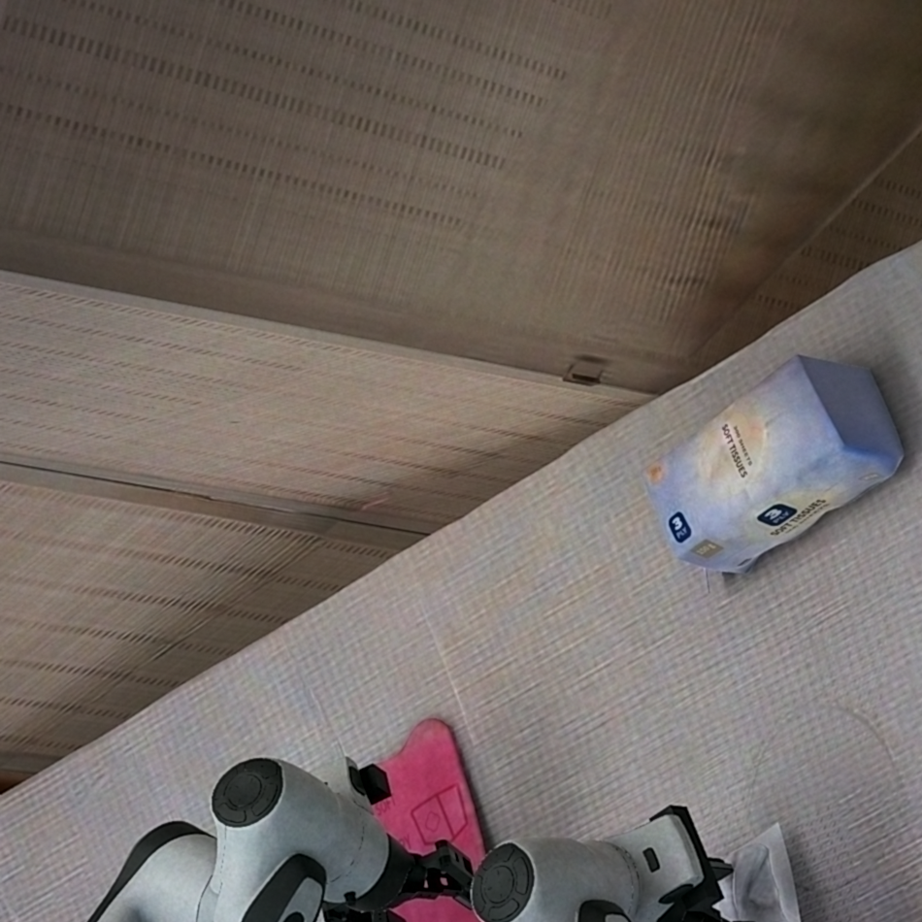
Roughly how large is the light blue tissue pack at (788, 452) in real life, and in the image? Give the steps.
True size ≈ 23.2 cm
Edge pixels: (665, 535), (879, 391)
Apparent size = √((879 - 665)² + (535 - 391)²) = 258 px
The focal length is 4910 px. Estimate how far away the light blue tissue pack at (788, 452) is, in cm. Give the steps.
Distance = focal length · true size / apparent size = 4910 · 23.2 / 258 = 441.5 cm
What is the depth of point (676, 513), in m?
4.428
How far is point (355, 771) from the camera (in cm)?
442.8
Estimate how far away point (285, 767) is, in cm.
428.3
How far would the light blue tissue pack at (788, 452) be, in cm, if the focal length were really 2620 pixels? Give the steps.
Distance = focal length · true size / apparent size = 2620 · 23.2 / 258 = 235.6 cm
